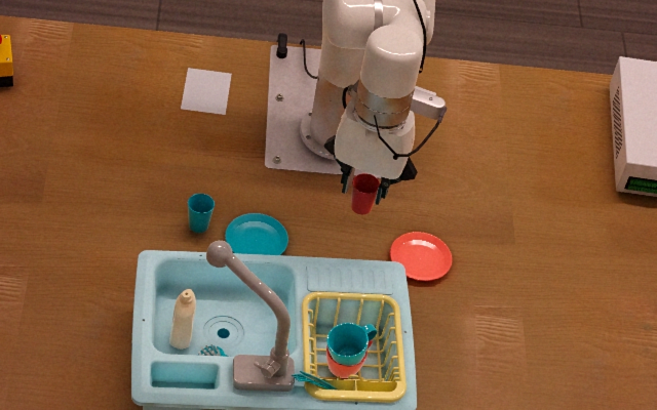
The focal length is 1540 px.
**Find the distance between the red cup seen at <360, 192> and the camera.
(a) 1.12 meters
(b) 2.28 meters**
b

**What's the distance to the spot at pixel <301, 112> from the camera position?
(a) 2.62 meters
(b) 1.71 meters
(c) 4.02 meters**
a

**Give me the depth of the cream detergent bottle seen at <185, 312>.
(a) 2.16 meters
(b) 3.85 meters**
a

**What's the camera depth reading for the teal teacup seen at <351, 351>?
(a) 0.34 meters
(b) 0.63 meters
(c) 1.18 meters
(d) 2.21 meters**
d

